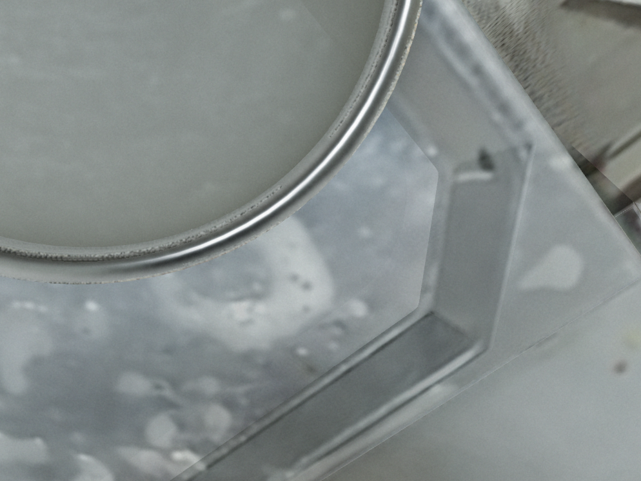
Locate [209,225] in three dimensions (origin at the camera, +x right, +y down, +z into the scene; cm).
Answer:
(-2.6, -0.3, 14.9)

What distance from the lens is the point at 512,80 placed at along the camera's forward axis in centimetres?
18.9

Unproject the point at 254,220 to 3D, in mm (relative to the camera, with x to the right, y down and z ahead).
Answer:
(-15, -5, 148)

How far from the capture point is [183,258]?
148 mm

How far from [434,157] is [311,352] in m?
0.087

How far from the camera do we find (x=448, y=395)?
0.235 m

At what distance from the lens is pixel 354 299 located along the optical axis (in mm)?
233

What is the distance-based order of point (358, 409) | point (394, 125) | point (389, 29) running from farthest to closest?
point (358, 409)
point (394, 125)
point (389, 29)

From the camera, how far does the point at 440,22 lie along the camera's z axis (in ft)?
0.602

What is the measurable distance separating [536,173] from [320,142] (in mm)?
83

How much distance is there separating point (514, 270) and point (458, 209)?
2.7 centimetres

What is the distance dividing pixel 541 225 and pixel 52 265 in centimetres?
14.6

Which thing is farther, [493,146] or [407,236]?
[407,236]

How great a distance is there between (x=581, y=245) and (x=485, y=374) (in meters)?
0.058

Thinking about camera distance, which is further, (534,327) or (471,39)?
(534,327)

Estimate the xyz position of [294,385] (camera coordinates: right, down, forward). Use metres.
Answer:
(-0.010, 0.056, 0.249)

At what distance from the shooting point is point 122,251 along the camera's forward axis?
0.146 metres

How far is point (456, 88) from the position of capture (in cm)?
19.4

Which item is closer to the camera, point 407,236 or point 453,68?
point 453,68

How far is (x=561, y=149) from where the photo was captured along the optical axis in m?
0.197

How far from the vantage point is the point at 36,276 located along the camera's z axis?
0.472ft

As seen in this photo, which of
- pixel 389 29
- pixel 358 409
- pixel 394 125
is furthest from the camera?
pixel 358 409
